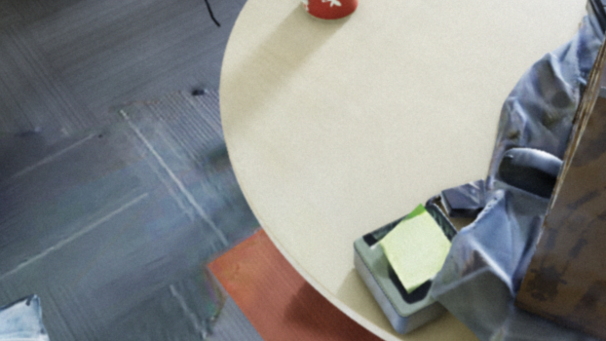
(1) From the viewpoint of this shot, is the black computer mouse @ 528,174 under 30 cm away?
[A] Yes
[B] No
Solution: [B] No
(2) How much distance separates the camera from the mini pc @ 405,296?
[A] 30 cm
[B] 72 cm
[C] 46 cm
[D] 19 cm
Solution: [B] 72 cm
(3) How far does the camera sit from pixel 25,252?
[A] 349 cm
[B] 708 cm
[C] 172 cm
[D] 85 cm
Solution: [C] 172 cm
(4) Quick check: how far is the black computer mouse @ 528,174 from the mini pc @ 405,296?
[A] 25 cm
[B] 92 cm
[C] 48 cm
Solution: [A] 25 cm
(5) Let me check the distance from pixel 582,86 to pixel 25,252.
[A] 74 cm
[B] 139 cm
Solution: [B] 139 cm
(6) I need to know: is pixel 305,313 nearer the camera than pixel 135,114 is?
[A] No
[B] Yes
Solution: [B] Yes
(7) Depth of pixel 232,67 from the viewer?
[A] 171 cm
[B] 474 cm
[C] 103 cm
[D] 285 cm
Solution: [C] 103 cm
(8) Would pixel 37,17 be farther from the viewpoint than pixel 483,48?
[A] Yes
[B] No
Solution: [A] Yes
